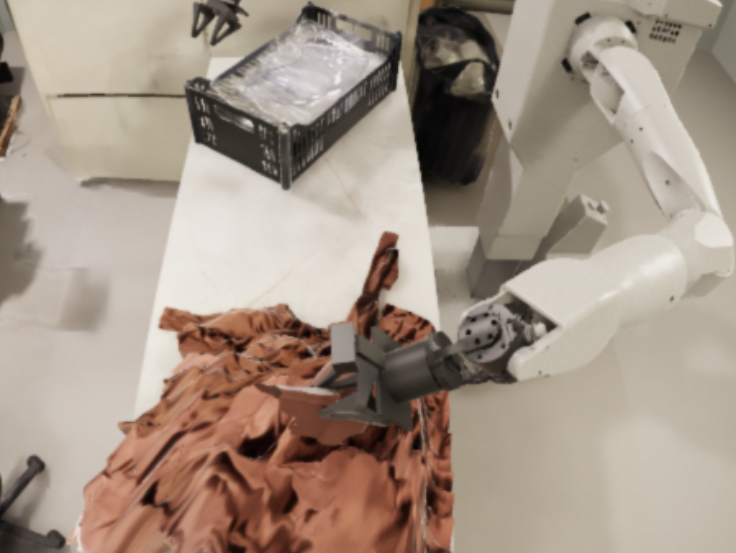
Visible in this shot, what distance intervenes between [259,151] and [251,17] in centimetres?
82.5

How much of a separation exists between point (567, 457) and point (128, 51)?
2.134 m

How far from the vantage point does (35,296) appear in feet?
6.613

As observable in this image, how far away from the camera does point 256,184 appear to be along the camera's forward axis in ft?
4.010

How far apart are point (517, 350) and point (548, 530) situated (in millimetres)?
1485

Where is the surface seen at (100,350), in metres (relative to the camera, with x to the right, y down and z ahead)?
(-0.979, 0.268, 1.914)

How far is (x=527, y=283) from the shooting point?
0.581m

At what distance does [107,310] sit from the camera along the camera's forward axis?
2.013 meters

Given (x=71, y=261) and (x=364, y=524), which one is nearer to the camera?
(x=364, y=524)

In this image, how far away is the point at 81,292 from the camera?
6.716 ft

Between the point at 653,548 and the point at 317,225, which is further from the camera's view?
the point at 653,548

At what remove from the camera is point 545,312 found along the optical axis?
0.545 meters

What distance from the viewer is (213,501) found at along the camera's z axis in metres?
0.665

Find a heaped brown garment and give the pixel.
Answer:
[204,473]

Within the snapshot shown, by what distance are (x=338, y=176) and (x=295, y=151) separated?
124mm

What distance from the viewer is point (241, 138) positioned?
3.879 ft

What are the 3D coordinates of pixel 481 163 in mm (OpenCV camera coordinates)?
(495, -486, 2403)

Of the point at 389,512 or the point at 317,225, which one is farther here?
the point at 317,225
